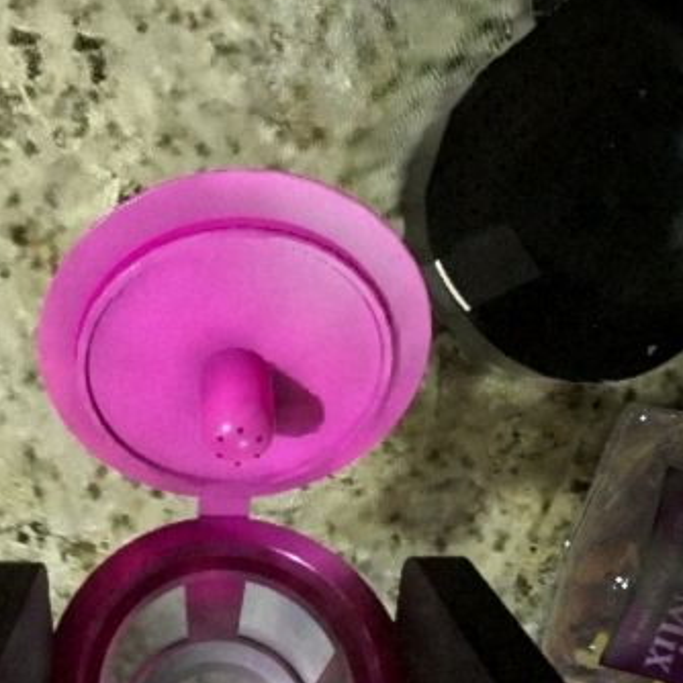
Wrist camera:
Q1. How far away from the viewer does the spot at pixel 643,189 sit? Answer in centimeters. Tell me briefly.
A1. Roughly 25.7 cm.

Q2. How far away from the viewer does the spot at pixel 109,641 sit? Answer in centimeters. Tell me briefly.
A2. Roughly 8.0 cm.

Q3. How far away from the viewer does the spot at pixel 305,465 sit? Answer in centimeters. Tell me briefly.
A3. Roughly 9.0 cm.

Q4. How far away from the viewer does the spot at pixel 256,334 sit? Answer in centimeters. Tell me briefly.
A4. Roughly 7.7 cm.

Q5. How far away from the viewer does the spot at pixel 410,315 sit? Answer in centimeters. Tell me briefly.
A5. Roughly 8.2 cm.

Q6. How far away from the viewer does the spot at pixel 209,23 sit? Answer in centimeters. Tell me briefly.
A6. Roughly 24.9 cm.

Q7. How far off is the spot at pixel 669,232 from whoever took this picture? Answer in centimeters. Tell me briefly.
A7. It's 25.9 cm away.

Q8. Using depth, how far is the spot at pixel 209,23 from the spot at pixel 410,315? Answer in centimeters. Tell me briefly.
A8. Straight line: 21.0 cm.

